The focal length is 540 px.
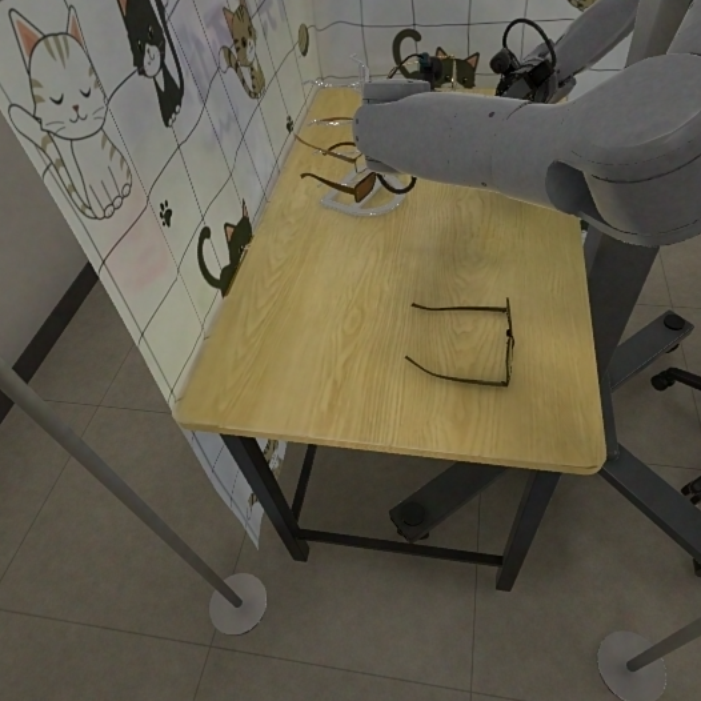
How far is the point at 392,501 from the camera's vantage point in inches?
56.86

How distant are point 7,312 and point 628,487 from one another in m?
1.864

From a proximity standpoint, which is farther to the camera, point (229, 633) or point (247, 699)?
point (229, 633)

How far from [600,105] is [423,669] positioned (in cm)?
120.0

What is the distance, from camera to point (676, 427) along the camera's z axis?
4.862ft

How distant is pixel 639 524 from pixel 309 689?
0.883m

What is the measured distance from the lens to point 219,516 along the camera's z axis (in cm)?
147.7

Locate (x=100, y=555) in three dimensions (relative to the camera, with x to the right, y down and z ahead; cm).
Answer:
(-65.0, 53.6, 144.8)

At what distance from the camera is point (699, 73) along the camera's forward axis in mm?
345

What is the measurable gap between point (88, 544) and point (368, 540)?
78.2 cm

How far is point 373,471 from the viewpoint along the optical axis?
1507 millimetres

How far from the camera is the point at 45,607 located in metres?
1.381

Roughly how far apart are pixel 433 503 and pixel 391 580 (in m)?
0.225

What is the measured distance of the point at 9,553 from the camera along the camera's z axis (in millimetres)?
1481

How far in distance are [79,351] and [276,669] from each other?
1258 millimetres

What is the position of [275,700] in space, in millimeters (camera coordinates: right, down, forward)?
(-163, 766, 1192)

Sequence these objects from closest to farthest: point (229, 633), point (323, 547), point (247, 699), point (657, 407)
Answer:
point (247, 699)
point (229, 633)
point (323, 547)
point (657, 407)

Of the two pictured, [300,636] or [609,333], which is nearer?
[609,333]

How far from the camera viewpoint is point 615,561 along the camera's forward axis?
128.1cm

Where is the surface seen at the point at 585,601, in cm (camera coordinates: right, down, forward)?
(55.1, 58.7, 123.5)

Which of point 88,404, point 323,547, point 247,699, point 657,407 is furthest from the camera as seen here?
point 88,404

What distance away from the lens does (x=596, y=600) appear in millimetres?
1234

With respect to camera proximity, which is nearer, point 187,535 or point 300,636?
point 300,636
